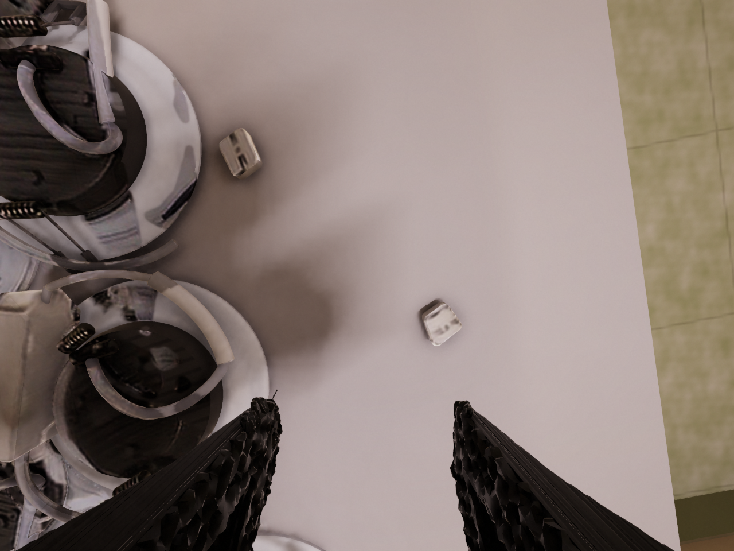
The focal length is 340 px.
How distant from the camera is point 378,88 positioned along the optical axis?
0.186 metres

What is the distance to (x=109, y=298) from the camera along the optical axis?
0.187 metres

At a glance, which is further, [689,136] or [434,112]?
[689,136]

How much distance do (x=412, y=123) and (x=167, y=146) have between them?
12.9cm

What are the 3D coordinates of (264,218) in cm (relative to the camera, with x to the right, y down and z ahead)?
(-5.7, -3.2, 19.2)

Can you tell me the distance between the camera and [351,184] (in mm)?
190

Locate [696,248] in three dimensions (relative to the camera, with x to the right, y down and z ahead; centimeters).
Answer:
(72.2, -6.0, 75.3)

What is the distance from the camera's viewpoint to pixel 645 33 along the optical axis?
71.6cm

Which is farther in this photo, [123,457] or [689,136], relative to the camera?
[689,136]

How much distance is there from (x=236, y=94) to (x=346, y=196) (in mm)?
80

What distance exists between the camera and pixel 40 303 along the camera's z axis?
0.531ft

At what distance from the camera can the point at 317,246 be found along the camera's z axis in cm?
19.3

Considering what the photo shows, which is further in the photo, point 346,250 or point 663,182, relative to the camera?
point 663,182

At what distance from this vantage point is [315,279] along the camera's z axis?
0.638 ft

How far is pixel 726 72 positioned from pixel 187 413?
1124 mm

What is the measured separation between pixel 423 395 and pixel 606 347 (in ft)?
0.355

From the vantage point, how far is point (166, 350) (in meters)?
0.170
